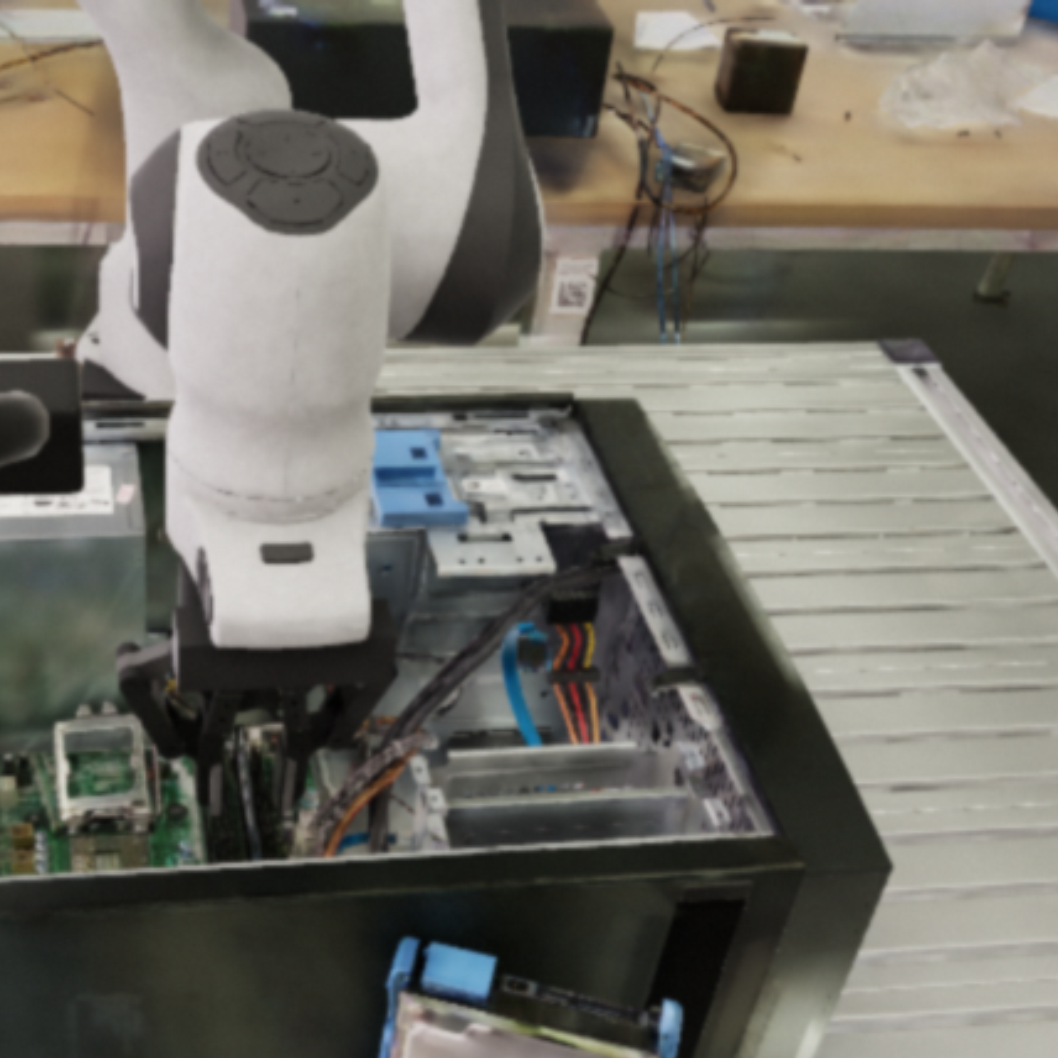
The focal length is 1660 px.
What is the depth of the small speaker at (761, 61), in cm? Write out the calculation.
Actual size ~ 8.7 cm
Edges: (750, 113), (769, 29)
Size in pixels = sqrt((769 - 750)**2 + (113 - 29)**2) = 86 px
Distance from the camera = focal length * actual size / size in pixels = 1660 * 8.7 / 86 = 167.9 cm
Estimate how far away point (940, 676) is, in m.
1.043
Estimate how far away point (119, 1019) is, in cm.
67.1
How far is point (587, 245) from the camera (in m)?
1.656
